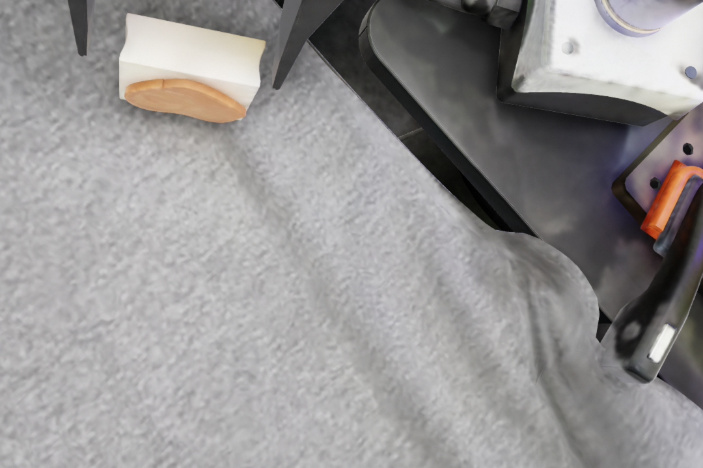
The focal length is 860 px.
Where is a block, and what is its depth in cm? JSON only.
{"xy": [155, 66], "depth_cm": 31.2}
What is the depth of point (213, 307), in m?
0.360
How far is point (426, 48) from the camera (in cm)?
39.5
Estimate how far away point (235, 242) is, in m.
0.364
